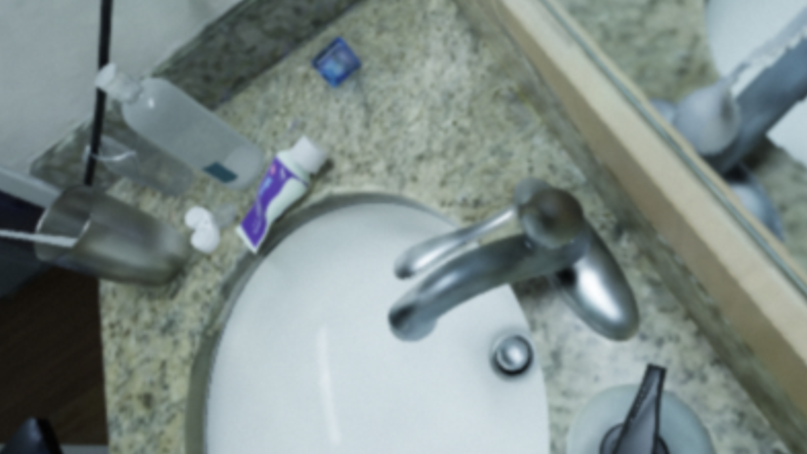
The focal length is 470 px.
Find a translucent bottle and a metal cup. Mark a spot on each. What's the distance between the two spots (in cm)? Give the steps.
Translucent bottle: pixel (218, 157), depth ≈ 50.2 cm
Metal cup: pixel (109, 251), depth ≈ 46.0 cm
Offset in the image plane ≈ 13.2 cm
Depth offset = 50.2 - 46.0 = 4.2 cm
Total distance = √(offset in the image plane² + depth offset²) = √(13.2² + 4.2²) = 13.9 cm
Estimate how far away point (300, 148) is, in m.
0.48
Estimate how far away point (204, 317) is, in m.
0.50
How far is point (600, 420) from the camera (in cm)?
21.7
